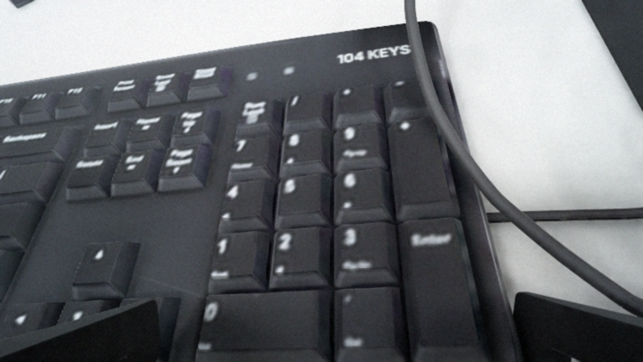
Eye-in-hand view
If the gripper moves 5 centimetres in the direction it points, is it still short of the cable at (539, 214), or not? Format: JSON
=> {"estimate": false}
Compute the x-y correction (tool frame, no approach) needed to point the gripper at the cable at (539, 214). (Unit: centimeters) Format: JSON Positive means right and up.
=> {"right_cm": 6.6, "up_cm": 1.9}
